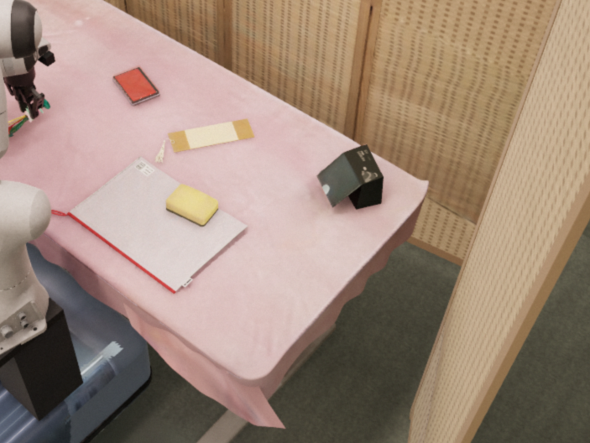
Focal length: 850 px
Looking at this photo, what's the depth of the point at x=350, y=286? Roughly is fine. ~195 cm
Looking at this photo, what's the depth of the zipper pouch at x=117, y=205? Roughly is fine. ~201 cm
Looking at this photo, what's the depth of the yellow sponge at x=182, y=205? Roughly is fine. ~198 cm
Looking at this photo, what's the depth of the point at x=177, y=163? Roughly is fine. ~211 cm
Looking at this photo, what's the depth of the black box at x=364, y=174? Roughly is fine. ~200 cm
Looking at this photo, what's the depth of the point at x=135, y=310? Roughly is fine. ~188 cm
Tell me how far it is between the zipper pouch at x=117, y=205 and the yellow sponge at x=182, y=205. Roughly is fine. ~16 cm
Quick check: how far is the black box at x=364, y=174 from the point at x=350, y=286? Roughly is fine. ~27 cm
